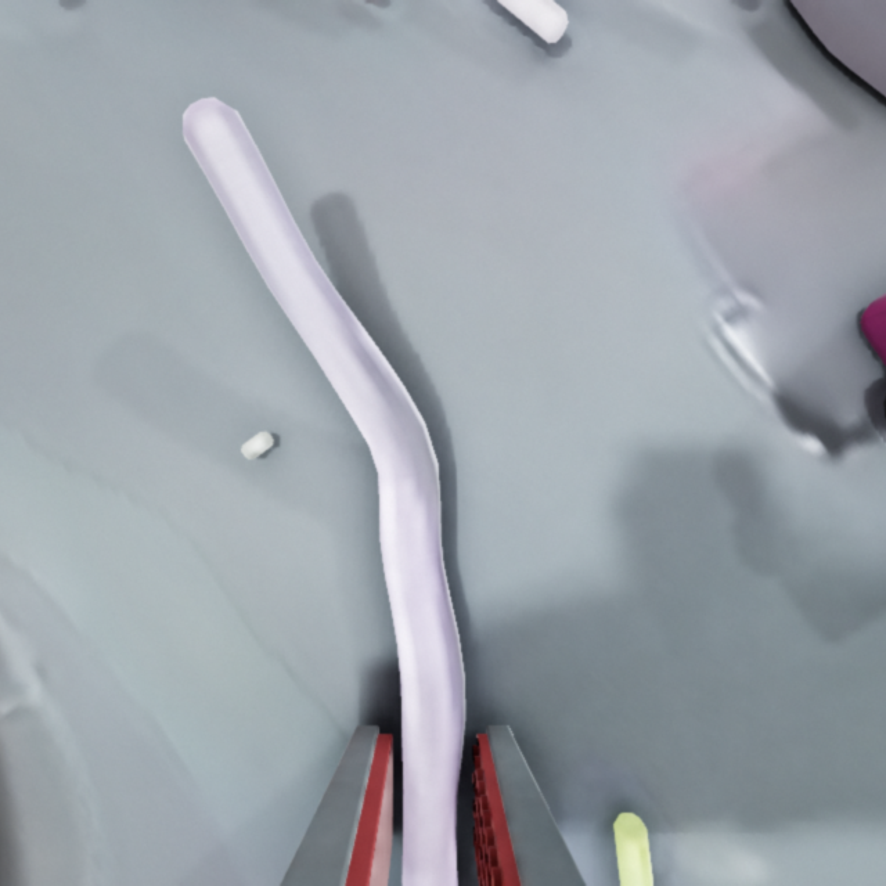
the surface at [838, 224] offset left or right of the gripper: 96 mm right.
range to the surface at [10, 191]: 113 mm.
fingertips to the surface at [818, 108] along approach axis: 7 mm.
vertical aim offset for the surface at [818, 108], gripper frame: 152 mm up.
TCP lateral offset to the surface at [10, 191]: 100 mm left.
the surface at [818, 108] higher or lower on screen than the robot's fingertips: Higher.
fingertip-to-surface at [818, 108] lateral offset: 94 mm right.
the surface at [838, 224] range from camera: 113 mm.
